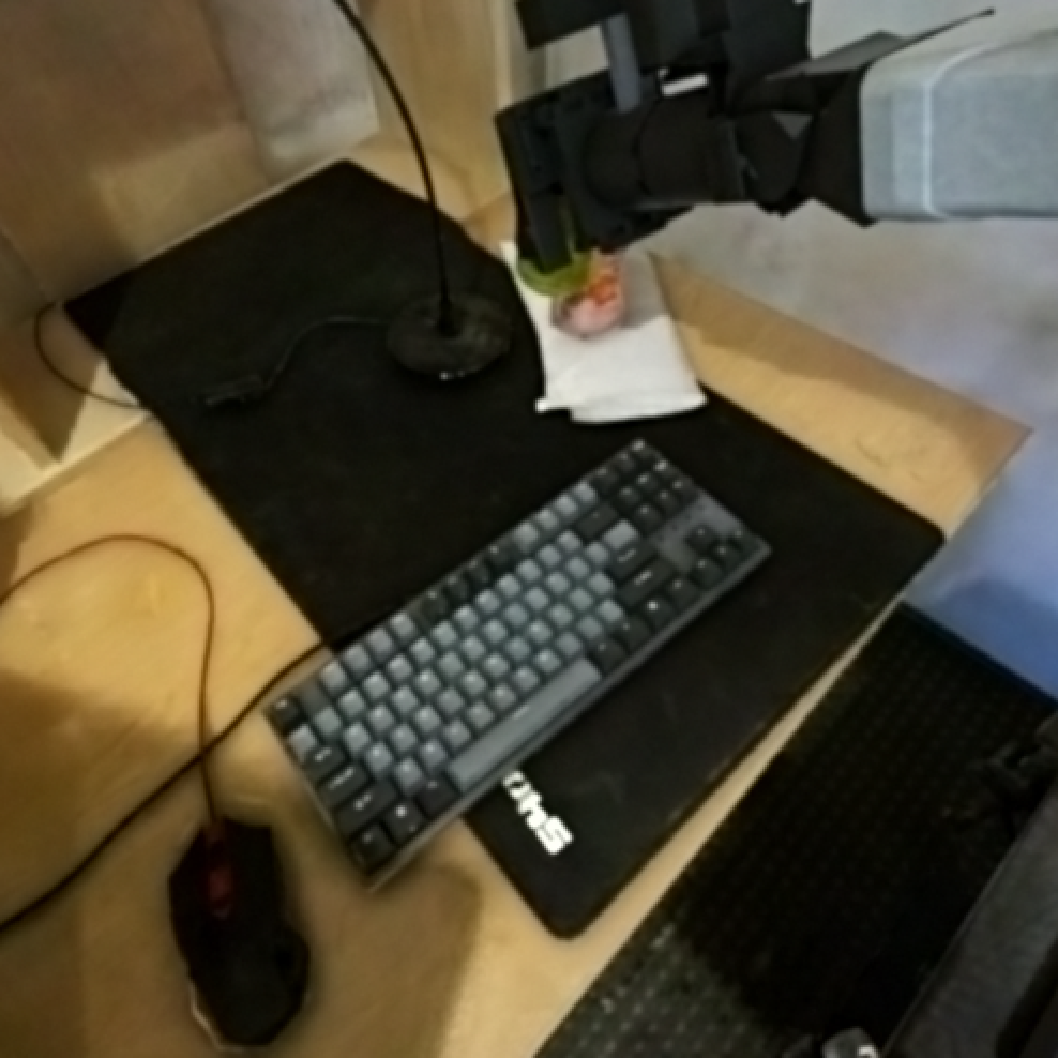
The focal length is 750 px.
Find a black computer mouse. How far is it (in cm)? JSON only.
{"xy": [240, 1001], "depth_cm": 40.2}
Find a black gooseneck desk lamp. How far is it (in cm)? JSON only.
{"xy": [474, 348], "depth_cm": 71.8}
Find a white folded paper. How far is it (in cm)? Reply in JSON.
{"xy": [650, 354], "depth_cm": 70.2}
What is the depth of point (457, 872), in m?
0.455
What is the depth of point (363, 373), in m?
0.744
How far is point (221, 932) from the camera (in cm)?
41.8
